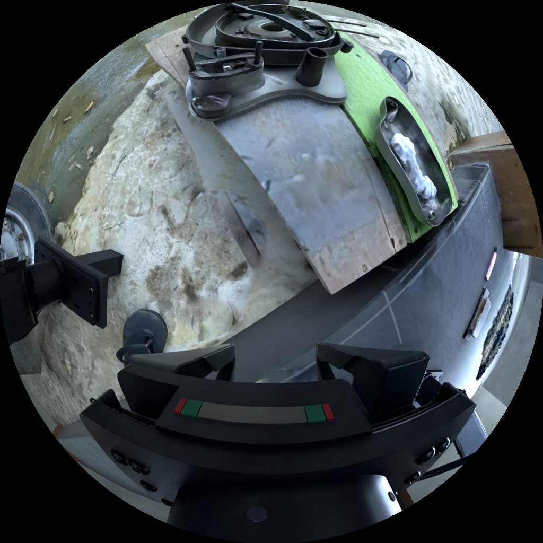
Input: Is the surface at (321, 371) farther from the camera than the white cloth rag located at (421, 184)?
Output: no
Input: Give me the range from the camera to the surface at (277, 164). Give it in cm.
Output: 18.0cm
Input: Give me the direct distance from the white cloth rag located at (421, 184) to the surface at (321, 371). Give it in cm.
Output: 25.5cm
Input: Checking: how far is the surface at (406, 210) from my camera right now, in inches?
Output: 7.8in
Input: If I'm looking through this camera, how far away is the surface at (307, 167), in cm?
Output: 18.2cm
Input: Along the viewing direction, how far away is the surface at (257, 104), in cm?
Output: 15.7cm
